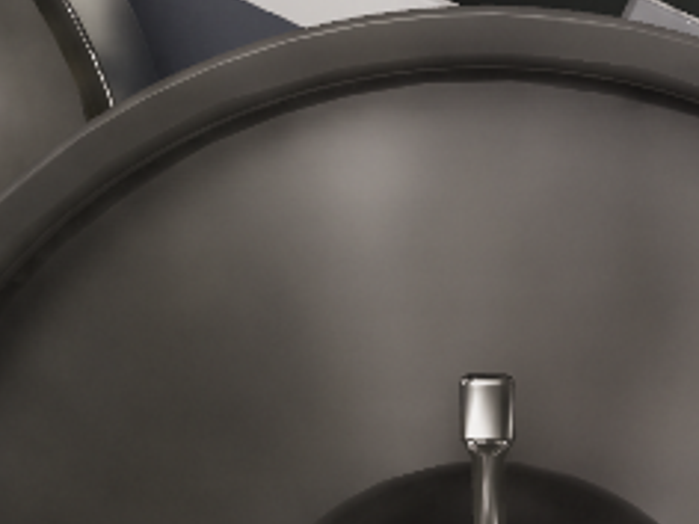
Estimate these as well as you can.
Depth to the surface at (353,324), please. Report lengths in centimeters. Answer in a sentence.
The range from the camera to the surface at (353,324) is 17.9 centimeters.
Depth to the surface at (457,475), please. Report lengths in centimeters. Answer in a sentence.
The range from the camera to the surface at (457,475) is 17.9 centimeters.
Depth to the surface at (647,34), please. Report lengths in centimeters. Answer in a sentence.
The range from the camera to the surface at (647,34) is 16.9 centimeters.
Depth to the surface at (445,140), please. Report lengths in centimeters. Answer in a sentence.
The range from the camera to the surface at (445,140) is 17.7 centimeters.
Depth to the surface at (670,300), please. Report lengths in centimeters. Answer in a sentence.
The range from the camera to the surface at (670,300) is 17.7 centimeters.
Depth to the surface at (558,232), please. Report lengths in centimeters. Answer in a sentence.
The range from the camera to the surface at (558,232) is 17.7 centimeters.
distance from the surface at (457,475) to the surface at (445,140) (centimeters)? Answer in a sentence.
A straight line from the surface at (457,475) to the surface at (445,140) would be 2.9 centimeters long.
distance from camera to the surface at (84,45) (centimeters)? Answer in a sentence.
Looking through the camera, the surface at (84,45) is about 22.3 centimeters away.
